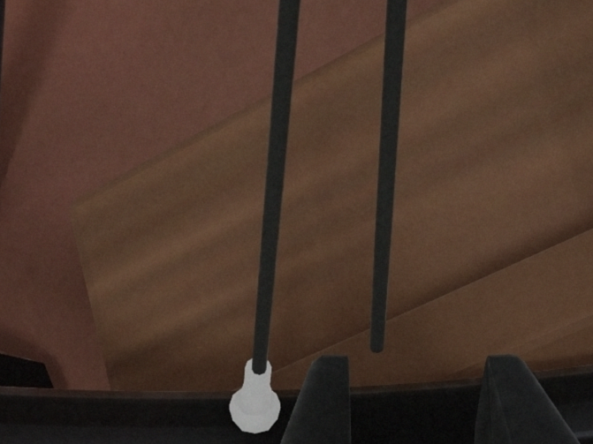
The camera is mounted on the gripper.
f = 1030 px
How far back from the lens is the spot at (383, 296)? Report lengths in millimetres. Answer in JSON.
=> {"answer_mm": 124}
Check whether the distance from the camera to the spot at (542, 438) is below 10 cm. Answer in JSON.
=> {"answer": true}
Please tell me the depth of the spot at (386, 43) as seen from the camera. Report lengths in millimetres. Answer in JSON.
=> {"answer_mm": 98}
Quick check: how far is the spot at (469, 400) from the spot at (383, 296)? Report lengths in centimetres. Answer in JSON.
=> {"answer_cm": 2.6}
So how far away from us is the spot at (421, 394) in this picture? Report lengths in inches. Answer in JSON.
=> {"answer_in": 5.5}
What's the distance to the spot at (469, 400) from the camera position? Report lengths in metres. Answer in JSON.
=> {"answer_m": 0.139}
